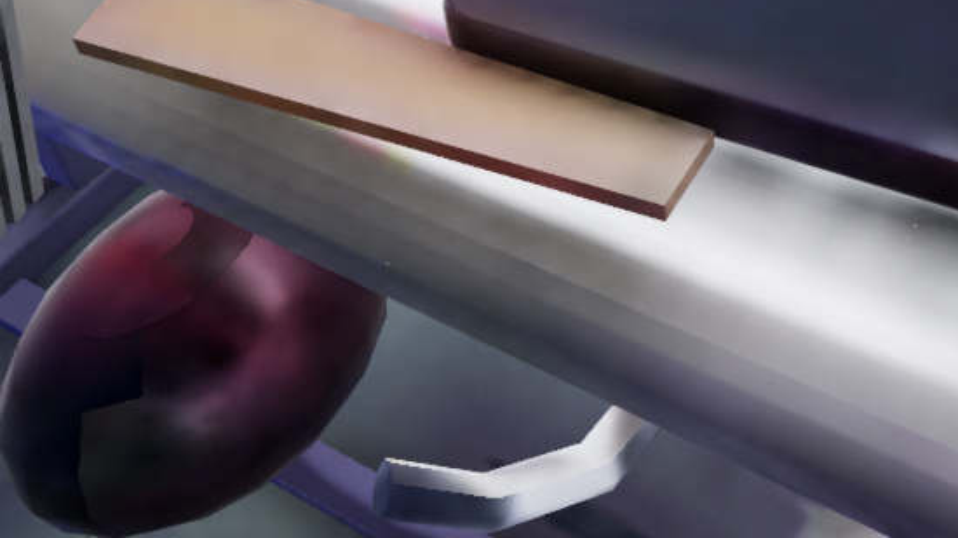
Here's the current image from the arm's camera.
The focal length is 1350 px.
| fingertip offset to the brown wooden strip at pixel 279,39 | left: 1.5 inches; down: 0.8 inches; forward: 2.6 inches |
| fingertip offset to point 662,190 | right: 0.5 inches; down: 1.2 inches; forward: 1.3 inches |
| fingertip offset to point 61,418 | left: 4.1 inches; down: 4.8 inches; forward: 5.3 inches |
